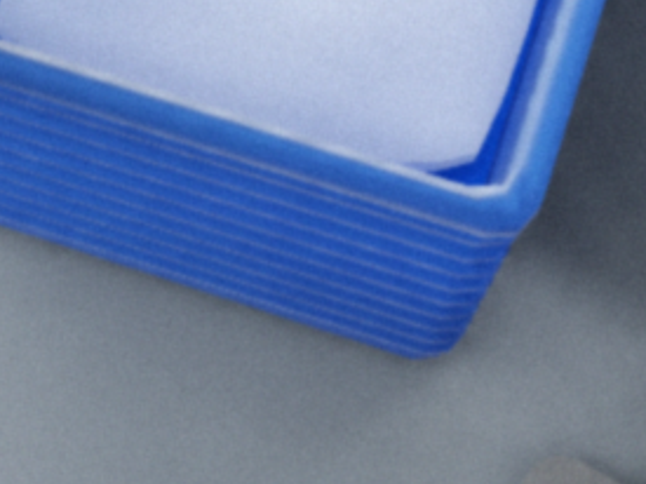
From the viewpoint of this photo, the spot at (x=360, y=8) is 1.19 m away.
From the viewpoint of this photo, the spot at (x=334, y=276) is 1.26 m away.
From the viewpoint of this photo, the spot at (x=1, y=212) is 1.37 m away.
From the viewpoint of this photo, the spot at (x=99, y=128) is 1.14 m away.
